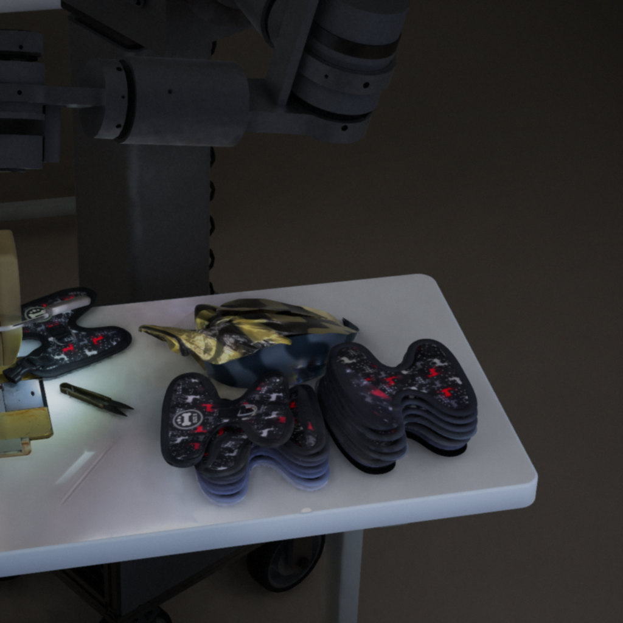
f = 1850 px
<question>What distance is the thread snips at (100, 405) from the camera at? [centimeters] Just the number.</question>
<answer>238</answer>
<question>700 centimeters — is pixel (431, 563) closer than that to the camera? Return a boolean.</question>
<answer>True</answer>
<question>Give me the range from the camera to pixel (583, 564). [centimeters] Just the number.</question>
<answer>324</answer>
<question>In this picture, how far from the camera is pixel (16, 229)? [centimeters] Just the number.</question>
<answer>406</answer>
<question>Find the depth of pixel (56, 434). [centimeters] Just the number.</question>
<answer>234</answer>
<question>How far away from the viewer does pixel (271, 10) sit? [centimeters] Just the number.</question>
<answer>217</answer>
